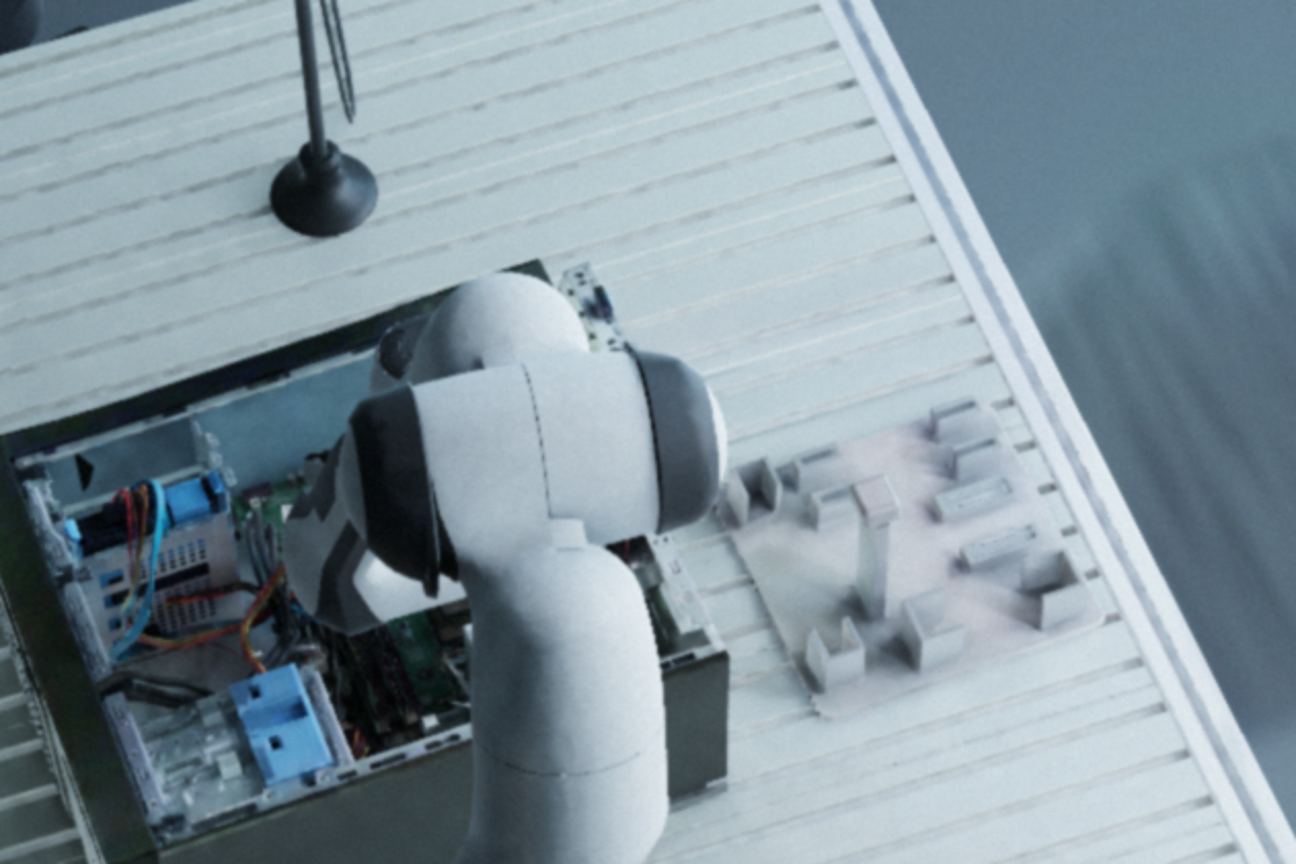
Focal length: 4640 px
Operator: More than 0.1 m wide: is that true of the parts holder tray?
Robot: Yes
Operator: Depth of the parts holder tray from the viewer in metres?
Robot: Approx. 3.32 m
